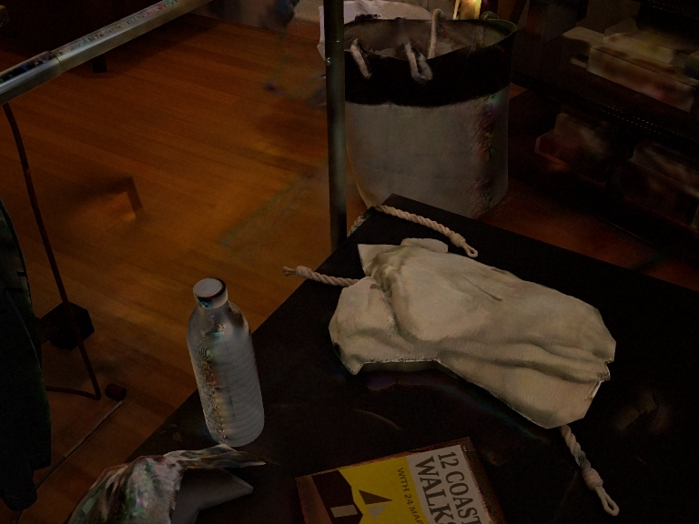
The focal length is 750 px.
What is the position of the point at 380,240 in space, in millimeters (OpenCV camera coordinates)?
(45, -30, 1064)

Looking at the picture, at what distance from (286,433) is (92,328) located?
87.5cm

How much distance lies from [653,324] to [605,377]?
16.6cm

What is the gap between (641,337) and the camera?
90.8 cm

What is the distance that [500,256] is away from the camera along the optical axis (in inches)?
40.62

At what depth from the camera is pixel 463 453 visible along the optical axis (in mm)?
758

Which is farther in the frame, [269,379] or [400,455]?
[269,379]

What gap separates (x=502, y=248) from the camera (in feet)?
3.425

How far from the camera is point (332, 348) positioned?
90.1 cm

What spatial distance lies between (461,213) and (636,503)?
115.5 centimetres

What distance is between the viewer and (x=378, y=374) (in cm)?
86.9

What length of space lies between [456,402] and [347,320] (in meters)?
0.152

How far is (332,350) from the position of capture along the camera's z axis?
2.950ft

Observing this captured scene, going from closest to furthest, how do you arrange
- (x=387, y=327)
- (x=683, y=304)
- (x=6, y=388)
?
(x=6, y=388) < (x=387, y=327) < (x=683, y=304)

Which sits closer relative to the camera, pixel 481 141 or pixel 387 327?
pixel 387 327

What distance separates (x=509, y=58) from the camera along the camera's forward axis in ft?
5.522

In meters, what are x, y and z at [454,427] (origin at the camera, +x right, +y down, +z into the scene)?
(0.113, 0.178, 0.809)
